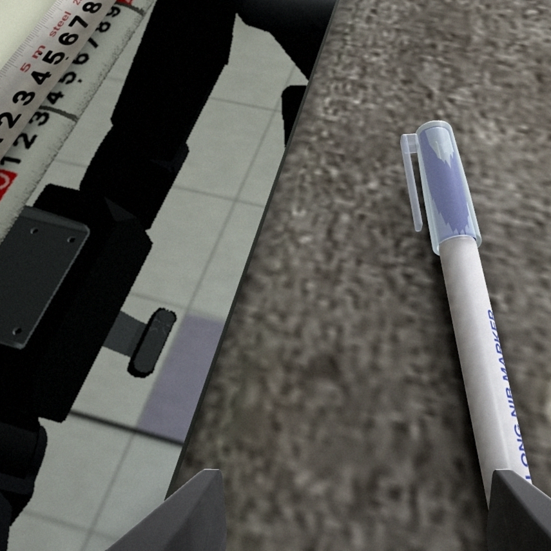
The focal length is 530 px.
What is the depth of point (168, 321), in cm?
13.9
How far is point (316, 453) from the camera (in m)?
0.127
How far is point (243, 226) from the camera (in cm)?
15.3
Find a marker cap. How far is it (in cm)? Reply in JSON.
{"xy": [441, 145], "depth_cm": 15.7}
